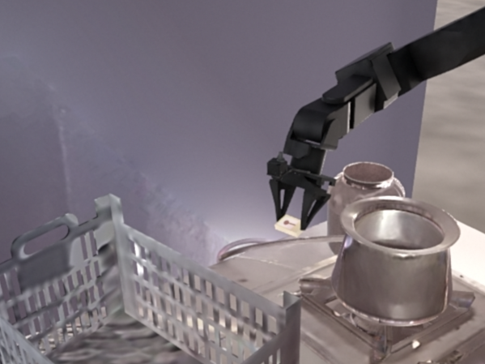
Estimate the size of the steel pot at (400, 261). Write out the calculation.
Real size ~ 15.6 cm
Edge pixels: (338, 253), (451, 269)
Size in the image = sqrt((451 - 338)**2 + (269 - 253)**2) = 114 px
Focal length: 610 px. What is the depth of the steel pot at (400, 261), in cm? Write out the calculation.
Depth = focal length * real size / size in the image = 610 * 15.6 / 114 = 83.5 cm
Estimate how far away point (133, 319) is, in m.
1.078
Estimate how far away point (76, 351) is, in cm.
99.9
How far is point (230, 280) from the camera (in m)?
0.855
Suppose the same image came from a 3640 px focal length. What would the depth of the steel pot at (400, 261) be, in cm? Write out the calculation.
Depth = focal length * real size / size in the image = 3640 * 15.6 / 114 = 498.1 cm
